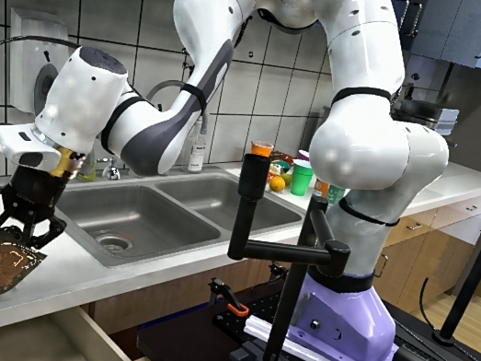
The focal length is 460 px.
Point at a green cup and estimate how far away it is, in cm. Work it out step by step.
Location: (299, 183)
Opposite edges: (299, 196), (304, 160)
Size in pixels = sqrt((304 - 299)^2 + (196 - 160)^2) = 36 px
Physical size: about 14.0 cm
Distance from the camera = focal length * physical size / size in pixels = 460 * 14.0 / 36 = 178.9 cm
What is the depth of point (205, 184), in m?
1.743
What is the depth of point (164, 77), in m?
1.566
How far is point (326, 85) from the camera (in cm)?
219.0
